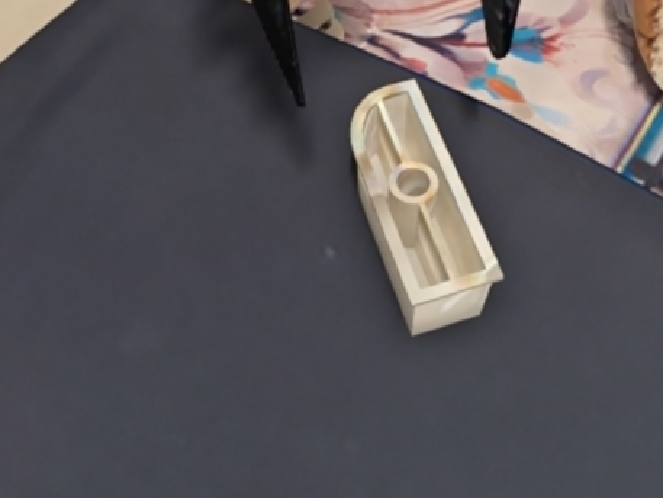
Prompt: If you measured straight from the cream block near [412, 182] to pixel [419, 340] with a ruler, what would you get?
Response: 4cm

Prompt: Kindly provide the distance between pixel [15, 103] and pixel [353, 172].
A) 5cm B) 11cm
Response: B

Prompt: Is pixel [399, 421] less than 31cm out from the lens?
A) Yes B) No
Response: A

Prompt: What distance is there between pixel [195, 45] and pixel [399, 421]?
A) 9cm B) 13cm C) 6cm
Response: B

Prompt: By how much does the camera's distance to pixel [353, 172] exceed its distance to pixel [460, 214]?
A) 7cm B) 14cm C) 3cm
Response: C

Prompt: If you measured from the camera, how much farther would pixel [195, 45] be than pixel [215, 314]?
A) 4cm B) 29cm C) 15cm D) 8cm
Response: A

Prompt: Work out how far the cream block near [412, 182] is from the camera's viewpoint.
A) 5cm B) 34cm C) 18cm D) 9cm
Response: C

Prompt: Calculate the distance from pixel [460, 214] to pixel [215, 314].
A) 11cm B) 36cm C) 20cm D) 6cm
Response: D

